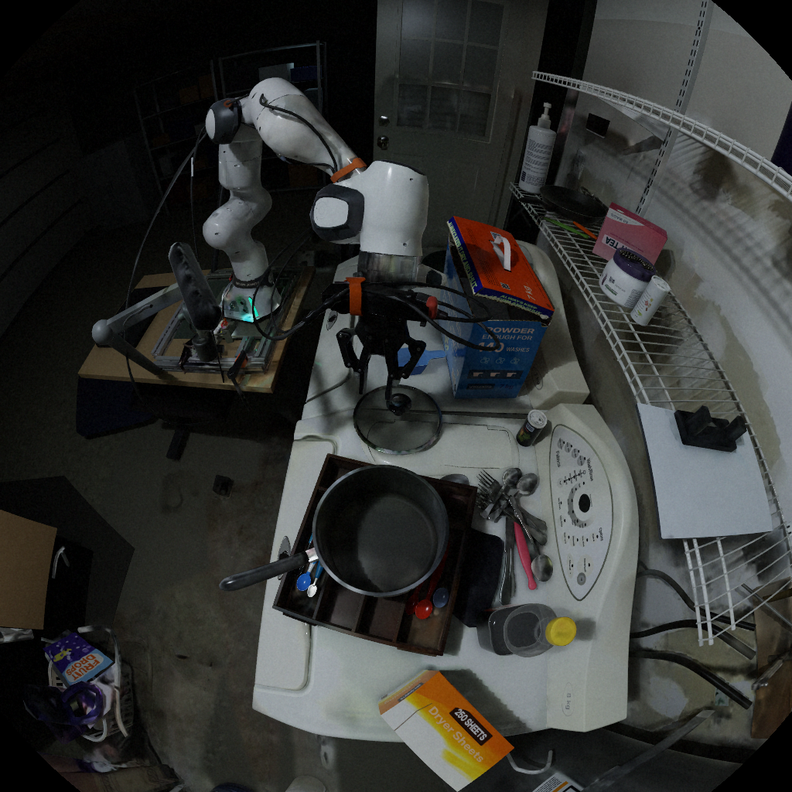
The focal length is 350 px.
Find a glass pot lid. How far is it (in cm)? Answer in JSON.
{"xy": [393, 418], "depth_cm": 72.5}
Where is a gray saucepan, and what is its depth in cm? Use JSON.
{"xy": [381, 541], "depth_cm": 55.2}
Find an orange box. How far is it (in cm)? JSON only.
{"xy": [441, 728], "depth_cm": 32.2}
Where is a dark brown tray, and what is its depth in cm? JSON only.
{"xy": [332, 604], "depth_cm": 52.6}
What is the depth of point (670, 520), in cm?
31.4
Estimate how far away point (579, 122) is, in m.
0.90
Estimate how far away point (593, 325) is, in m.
1.05
